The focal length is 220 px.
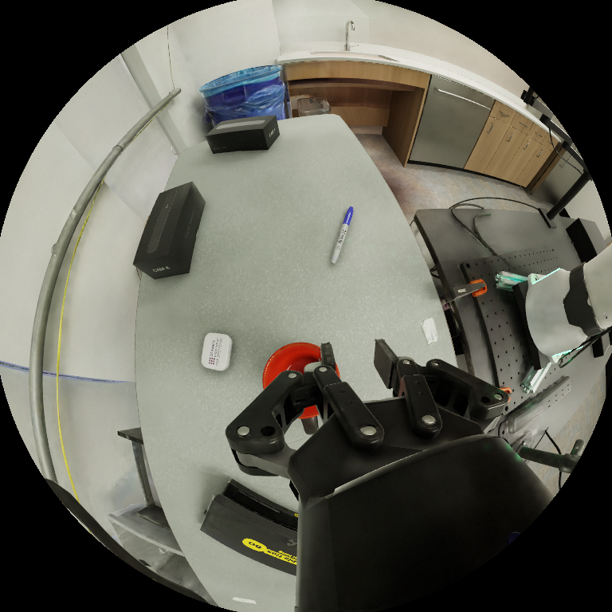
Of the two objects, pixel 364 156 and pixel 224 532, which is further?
pixel 364 156

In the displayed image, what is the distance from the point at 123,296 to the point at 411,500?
89.6 cm

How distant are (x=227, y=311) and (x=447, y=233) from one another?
455 millimetres

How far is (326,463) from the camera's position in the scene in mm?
60

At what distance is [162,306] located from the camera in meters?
0.374

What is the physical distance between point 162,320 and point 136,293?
19.44 inches

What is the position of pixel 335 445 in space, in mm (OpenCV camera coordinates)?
(11, 52, 68)

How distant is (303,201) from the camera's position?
0.421m

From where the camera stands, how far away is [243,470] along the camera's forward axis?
7.4 centimetres

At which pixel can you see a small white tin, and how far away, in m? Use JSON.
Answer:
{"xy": [215, 347], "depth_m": 0.323}

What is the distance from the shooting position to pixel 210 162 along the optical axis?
51.4cm

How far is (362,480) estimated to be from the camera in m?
0.036

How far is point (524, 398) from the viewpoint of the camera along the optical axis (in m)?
0.233

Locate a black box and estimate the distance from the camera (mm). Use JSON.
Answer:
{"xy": [273, 545], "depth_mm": 181}

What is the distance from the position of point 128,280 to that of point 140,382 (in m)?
0.516

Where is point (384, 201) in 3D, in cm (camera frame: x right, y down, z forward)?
(16.9, -22.5, 40.7)

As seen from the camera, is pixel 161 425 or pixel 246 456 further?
pixel 161 425

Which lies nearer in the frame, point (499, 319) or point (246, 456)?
point (246, 456)

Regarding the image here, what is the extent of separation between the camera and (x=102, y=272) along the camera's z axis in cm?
49.0
